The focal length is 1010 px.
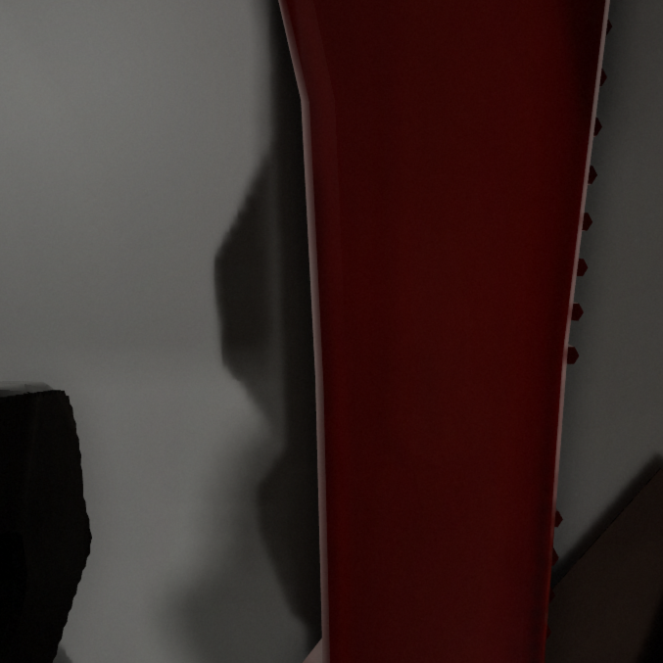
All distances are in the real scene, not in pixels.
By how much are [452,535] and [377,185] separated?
3.3 cm

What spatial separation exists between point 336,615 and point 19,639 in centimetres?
3.9

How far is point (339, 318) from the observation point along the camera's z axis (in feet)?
0.29

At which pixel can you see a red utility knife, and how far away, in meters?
(429, 311), 0.087 meters

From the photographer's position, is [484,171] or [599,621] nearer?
[484,171]

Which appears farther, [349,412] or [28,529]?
[349,412]

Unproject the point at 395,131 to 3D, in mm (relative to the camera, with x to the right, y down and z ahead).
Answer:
(5, -16, 82)

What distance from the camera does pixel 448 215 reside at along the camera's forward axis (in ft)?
0.28

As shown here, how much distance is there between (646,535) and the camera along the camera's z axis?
0.11m

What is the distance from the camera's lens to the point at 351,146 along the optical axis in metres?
0.08

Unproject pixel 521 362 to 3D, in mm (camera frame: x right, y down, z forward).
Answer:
(17, 3, 88)

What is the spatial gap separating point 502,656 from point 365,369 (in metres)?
0.03

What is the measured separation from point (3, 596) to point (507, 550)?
4.7 cm

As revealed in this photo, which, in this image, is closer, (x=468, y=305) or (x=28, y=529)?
(x=28, y=529)

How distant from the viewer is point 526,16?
7.9 cm

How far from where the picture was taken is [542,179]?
8.3cm

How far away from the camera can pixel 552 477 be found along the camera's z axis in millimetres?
91

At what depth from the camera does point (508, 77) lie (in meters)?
0.08
